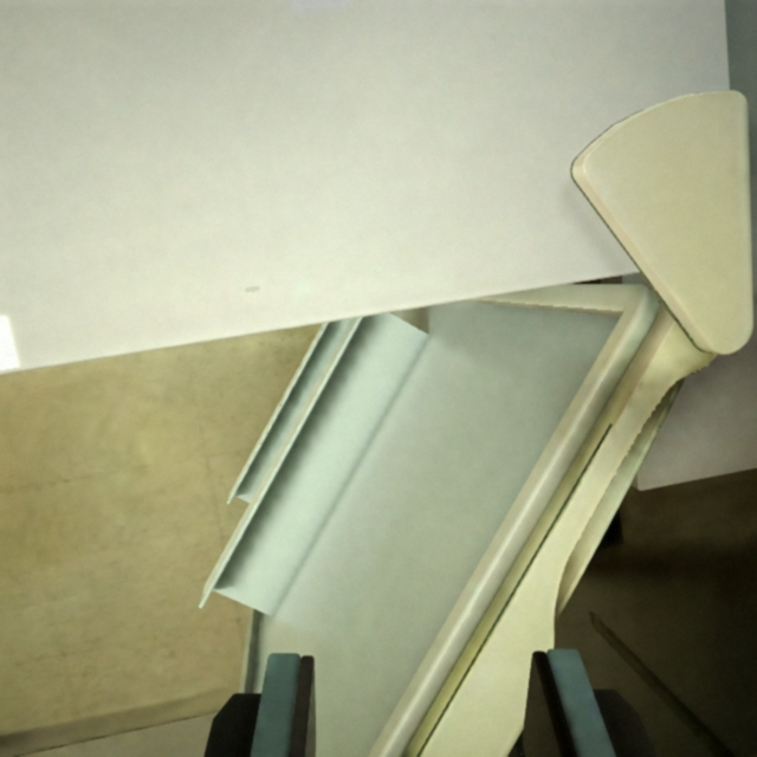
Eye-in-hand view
The arm's lateral step to align the jaws with the spot at pixel (578, 23) is 0.074 m to the right.
The along-axis distance from the fingertips to the spot at pixel (578, 23) works out to 0.213 m.
In the wrist camera image, pointing straight at the spot at pixel (118, 32) requires the gripper to move up.
Measured left/right from the fingertips, the spot at pixel (118, 32) sits 0.102 m to the left.
In the gripper's frame, the spot at pixel (578, 23)'s up/down displacement from the approach line is 0.127 m up.
The alignment correction needed for the spot at pixel (234, 208) in the gripper frame is 0.063 m to the left and 0.058 m up.
